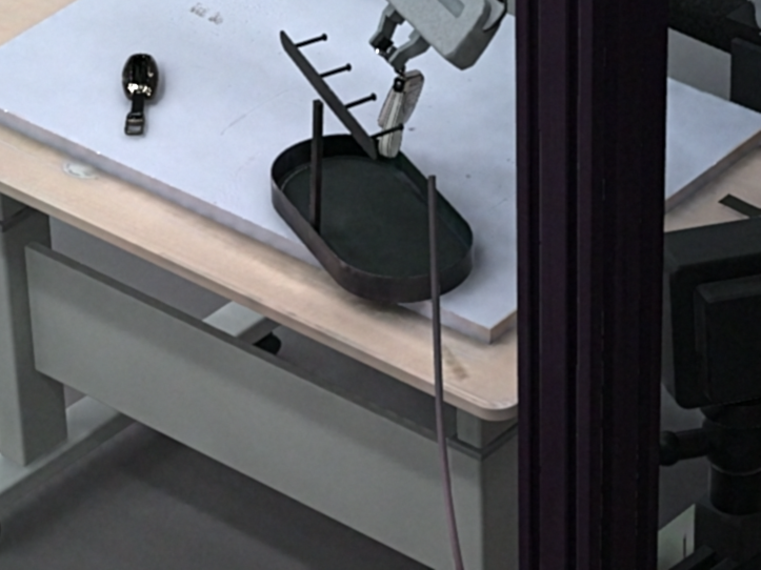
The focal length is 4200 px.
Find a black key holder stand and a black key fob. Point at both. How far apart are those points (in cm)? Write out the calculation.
Black key holder stand: at (363, 233), depth ≈ 447.3 cm
Black key fob: at (147, 86), depth ≈ 471.2 cm
Offset in the image plane ≈ 28.7 cm
Depth offset = 471.2 - 447.3 = 23.9 cm
Distance = √(offset in the image plane² + depth offset²) = √(28.7² + 23.9²) = 37.3 cm
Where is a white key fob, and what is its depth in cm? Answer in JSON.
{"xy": [392, 115], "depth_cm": 444.6}
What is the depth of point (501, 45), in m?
4.783
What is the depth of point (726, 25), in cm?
477.8
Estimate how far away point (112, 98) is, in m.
4.728
